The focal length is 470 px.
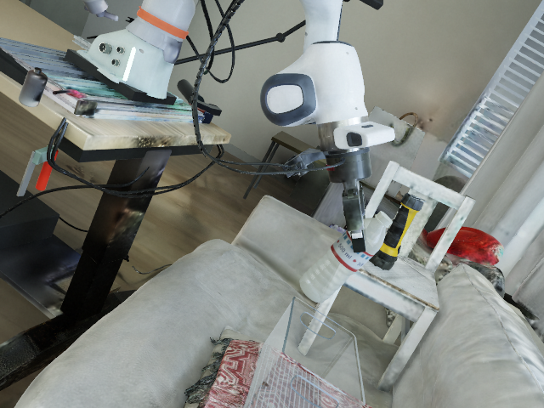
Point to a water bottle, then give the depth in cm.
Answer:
(331, 280), 82.7 cm

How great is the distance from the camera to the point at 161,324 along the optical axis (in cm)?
95.4

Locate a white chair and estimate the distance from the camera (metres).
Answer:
(414, 286), 1.198 metres

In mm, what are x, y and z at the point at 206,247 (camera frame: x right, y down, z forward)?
(-201, 134, 1426)

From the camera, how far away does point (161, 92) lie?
3.566ft

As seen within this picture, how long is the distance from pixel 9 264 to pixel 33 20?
28.61 inches

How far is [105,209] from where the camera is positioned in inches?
44.00

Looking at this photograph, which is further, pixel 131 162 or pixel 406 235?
pixel 406 235

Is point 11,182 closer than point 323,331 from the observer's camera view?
No

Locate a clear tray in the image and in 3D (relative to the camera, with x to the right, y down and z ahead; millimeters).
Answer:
[274, 387], at (3, 279, 712)

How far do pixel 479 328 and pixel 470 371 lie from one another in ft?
0.541

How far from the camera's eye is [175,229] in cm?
236.6

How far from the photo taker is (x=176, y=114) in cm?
117.3

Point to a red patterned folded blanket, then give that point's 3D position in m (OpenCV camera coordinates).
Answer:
(228, 381), at (-0.076, 0.309, 0.814)

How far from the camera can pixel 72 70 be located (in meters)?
1.044

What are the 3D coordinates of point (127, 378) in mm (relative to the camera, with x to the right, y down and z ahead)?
(-248, 300, 803)

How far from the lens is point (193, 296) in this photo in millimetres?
1097

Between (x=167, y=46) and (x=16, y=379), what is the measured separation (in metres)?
0.839

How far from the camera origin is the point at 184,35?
1.062 meters

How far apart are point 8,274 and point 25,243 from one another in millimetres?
166

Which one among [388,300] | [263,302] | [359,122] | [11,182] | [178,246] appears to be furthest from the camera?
[178,246]

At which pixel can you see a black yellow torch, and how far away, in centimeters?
(399, 229), 118.8 centimeters
